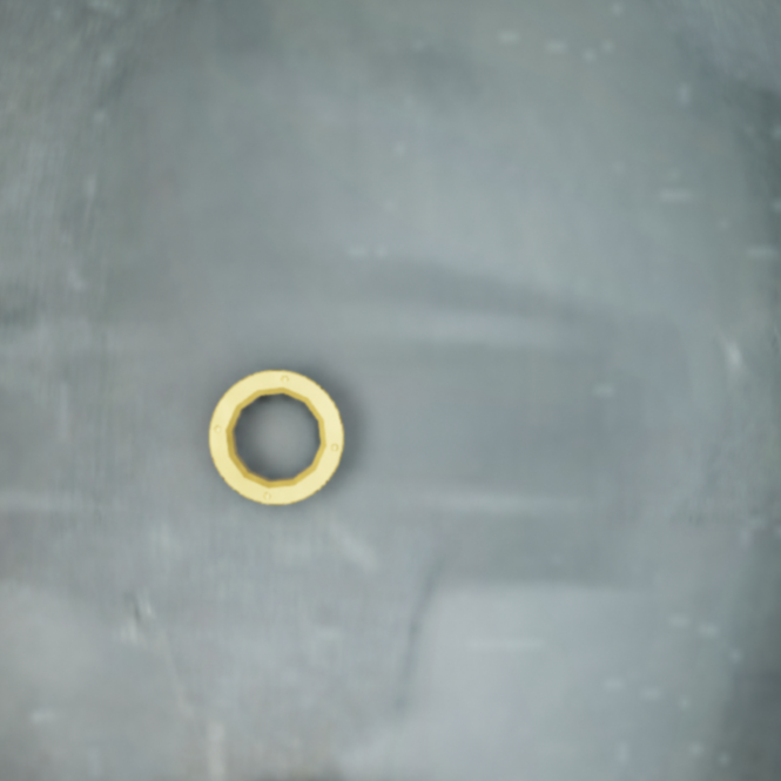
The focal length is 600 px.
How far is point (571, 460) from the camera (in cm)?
11.6
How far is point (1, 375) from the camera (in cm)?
11.4
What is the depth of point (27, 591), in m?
0.120
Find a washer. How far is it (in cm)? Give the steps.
Location: (227, 408)
Opposite edges: (276, 369), (276, 505)
Size in the image = 505 - 369 = 136 px
Real size ≈ 2.5 cm
Depth = focal length * real size / size in the image = 600 * 2.5 / 136 = 11.0 cm
